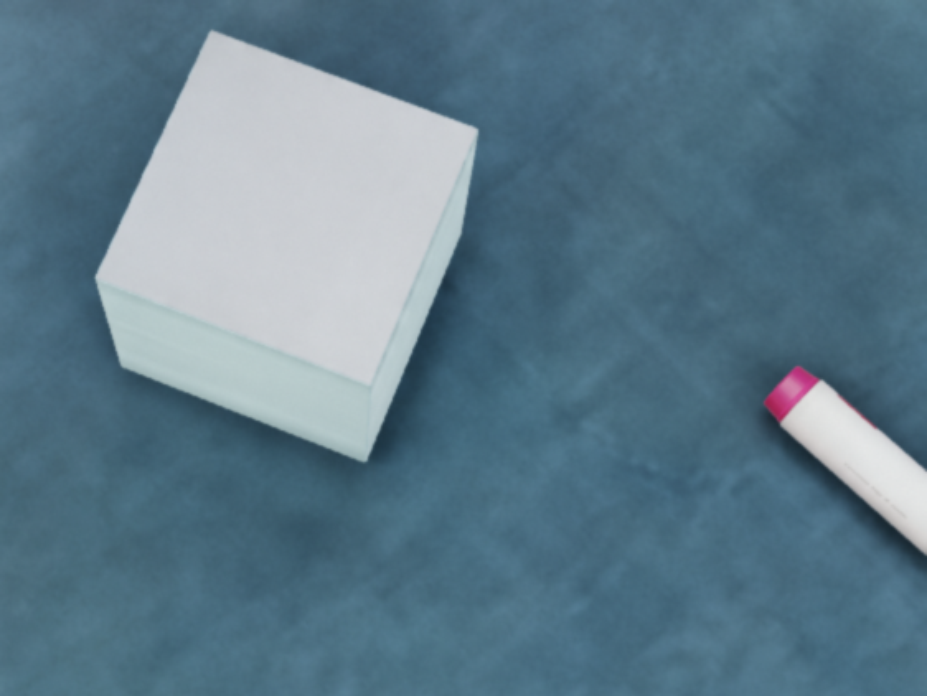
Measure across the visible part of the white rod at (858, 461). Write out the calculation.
Real size ~ 1.5 cm
Opposite edges: (843, 480), (883, 434)
Size in pixels = sqrt((883 - 843)**2 + (480 - 434)**2) = 61 px
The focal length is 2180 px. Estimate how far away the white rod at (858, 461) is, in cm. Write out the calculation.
Distance from the camera = focal length * real size / size in pixels = 2180 * 1.5 / 61 = 53.6 cm
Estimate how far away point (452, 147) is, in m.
0.52
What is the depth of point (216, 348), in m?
0.52
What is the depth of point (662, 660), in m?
0.55
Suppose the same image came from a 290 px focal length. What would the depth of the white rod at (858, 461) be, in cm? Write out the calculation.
Distance from the camera = focal length * real size / size in pixels = 290 * 1.5 / 61 = 7.1 cm
